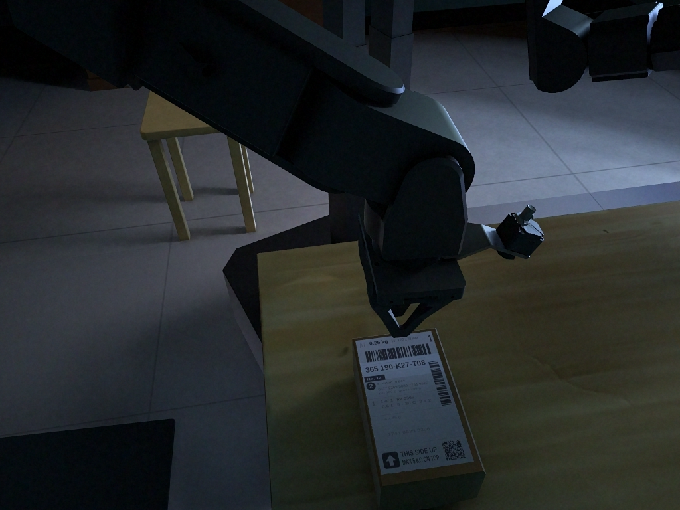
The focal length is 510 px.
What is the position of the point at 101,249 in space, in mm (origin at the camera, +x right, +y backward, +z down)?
(-856, -1827, -20)

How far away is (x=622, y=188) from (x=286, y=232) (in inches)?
54.25

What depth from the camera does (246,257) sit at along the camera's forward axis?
1403 millimetres

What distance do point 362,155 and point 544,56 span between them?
62.9cm

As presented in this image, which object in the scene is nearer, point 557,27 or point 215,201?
point 557,27

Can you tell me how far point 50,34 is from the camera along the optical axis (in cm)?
30.9

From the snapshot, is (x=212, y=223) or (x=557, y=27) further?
(x=212, y=223)

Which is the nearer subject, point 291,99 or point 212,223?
point 291,99

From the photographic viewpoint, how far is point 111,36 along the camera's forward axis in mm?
287

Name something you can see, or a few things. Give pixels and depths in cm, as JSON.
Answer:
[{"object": "small brown cardboard carton", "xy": [459, 479], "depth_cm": 40.6}, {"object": "wooden stool", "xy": [173, 117], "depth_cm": 158.9}, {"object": "white printed shipping label", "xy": [421, 384], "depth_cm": 46.3}]

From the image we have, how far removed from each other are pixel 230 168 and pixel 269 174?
0.181 metres

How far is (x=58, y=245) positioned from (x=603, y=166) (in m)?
2.153

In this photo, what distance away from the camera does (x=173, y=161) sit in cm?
189.0

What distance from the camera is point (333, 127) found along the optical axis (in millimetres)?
294

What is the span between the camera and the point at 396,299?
36.4 centimetres

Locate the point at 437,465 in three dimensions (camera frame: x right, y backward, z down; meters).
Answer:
(0.079, -0.410, 0.169)

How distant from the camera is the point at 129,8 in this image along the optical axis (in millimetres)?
282

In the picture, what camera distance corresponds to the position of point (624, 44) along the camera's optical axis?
72.1 cm
